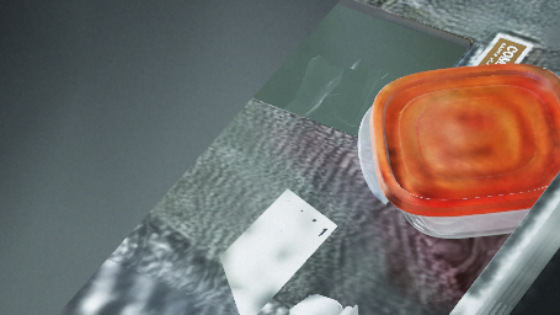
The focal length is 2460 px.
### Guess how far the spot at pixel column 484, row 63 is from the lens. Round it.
Looks like 7 feet.

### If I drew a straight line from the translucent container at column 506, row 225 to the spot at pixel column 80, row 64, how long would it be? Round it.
Around 3 feet, point to point.

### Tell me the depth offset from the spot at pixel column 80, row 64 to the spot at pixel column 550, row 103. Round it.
It's 3 feet deeper.

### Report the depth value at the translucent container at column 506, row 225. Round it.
The translucent container at column 506, row 225 sits about 6 feet away.

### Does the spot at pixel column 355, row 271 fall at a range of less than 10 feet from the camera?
yes

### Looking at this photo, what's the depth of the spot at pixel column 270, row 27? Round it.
About 4 feet.

